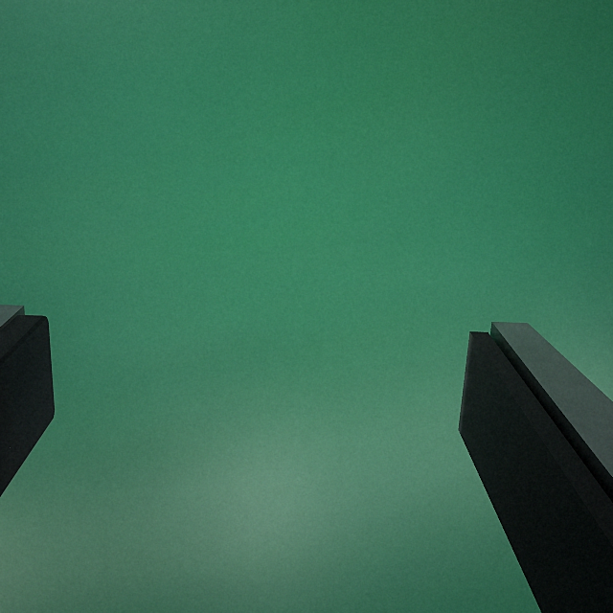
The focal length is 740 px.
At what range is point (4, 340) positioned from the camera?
0.072 metres

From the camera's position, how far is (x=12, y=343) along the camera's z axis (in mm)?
71

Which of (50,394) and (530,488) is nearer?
(530,488)

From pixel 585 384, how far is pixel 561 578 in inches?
0.79

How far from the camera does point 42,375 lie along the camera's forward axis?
79 mm

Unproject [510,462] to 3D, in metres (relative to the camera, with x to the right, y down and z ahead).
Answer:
(0.018, 0.014, 0.065)

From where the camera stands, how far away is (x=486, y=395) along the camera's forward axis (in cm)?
7.4

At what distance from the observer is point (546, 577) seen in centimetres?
5.6

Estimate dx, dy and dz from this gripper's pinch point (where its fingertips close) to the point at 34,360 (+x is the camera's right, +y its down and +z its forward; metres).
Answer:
(-0.023, -0.002, -0.007)

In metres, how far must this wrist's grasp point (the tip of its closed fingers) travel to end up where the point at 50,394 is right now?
0.023

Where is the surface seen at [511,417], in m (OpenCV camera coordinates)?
(0.018, 0.010, 0.065)

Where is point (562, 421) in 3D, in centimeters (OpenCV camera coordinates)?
(2.1, 1.0, 6.1)

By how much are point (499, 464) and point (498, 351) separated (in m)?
0.013

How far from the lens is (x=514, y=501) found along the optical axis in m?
0.064

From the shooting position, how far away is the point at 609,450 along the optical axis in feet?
0.181

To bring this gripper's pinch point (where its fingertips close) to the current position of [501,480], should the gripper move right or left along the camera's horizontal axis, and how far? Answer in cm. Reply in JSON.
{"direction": "right", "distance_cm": 2.3}

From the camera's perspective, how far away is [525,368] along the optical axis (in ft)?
0.232

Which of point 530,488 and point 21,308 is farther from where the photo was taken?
point 21,308

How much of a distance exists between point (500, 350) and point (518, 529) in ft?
0.065

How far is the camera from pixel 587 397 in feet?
0.210

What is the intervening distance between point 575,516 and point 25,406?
52 millimetres
